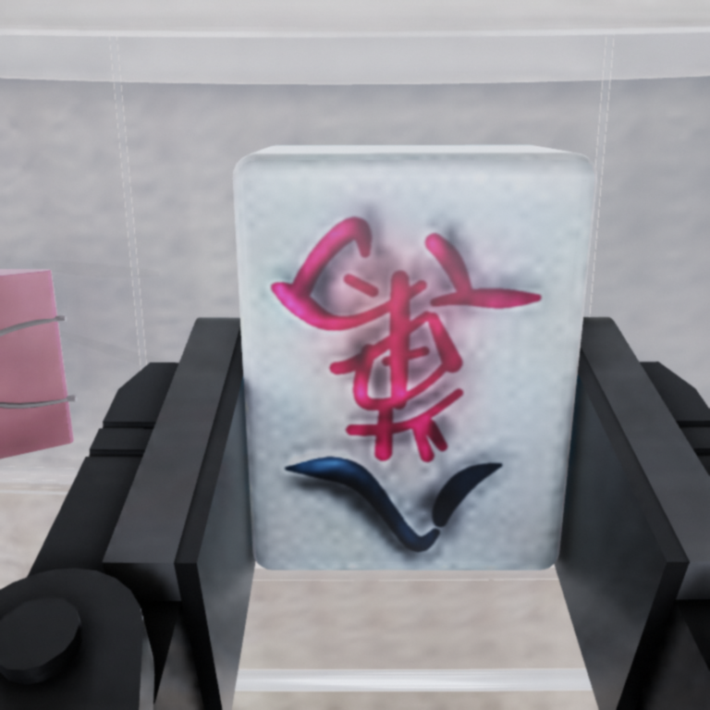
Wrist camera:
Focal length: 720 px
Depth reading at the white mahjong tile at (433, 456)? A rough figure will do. about 7 centimetres
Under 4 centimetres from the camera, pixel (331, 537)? no
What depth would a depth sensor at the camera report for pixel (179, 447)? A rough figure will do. about 6 centimetres
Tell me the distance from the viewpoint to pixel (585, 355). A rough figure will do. about 7 centimetres
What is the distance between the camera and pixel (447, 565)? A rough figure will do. about 7 centimetres
